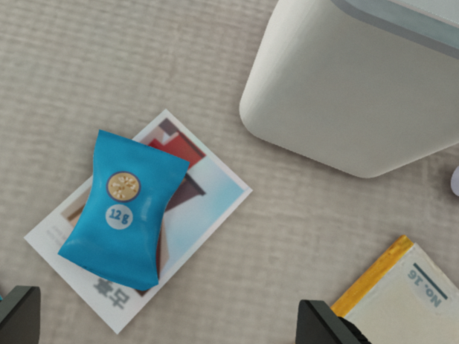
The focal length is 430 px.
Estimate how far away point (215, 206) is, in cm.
32.1
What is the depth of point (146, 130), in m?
0.33
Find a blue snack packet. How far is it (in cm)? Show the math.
Pixel: (109, 230)
Edges: (104, 278), (148, 146)
Size in pixels = sqrt((148 - 104)**2 + (278 - 146)**2) = 139 px
Actual size ~ 9.8 cm
Depth = focal length * actual size / size in pixels = 430 * 9.8 / 139 = 30.3 cm
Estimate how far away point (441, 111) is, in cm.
22.6
